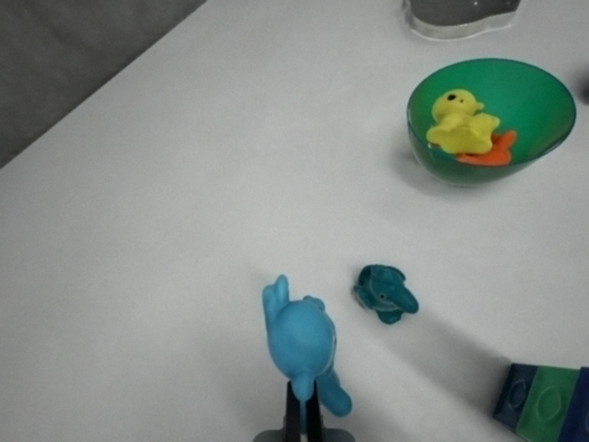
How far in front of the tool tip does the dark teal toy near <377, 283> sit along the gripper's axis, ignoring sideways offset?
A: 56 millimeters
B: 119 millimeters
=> B
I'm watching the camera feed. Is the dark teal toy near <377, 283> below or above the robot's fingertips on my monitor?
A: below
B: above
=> B
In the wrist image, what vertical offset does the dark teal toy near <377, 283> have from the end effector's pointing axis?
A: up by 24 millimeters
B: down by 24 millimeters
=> A
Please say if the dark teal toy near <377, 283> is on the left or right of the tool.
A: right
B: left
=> A
